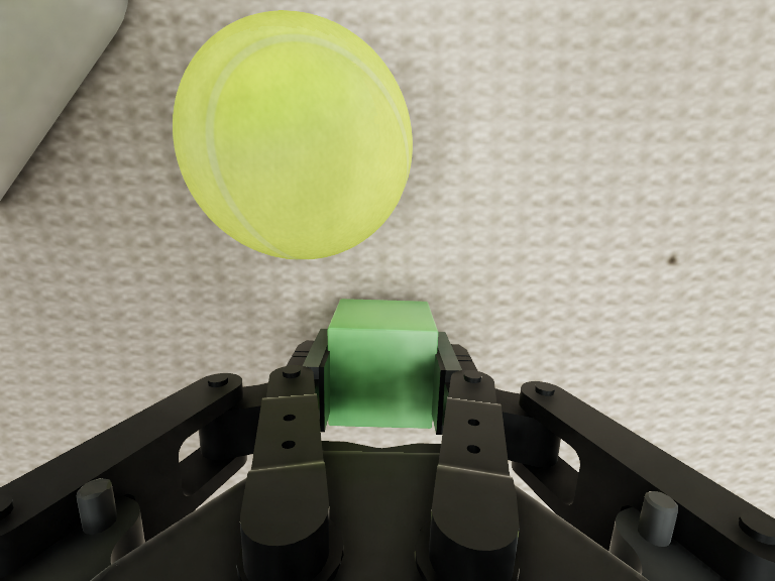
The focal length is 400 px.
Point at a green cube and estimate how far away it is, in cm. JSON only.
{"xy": [394, 363], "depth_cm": 13.2}
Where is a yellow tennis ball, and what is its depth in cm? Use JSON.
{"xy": [249, 110], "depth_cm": 8.7}
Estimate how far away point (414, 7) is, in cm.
14.0
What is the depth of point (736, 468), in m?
0.189
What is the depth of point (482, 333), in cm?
17.1
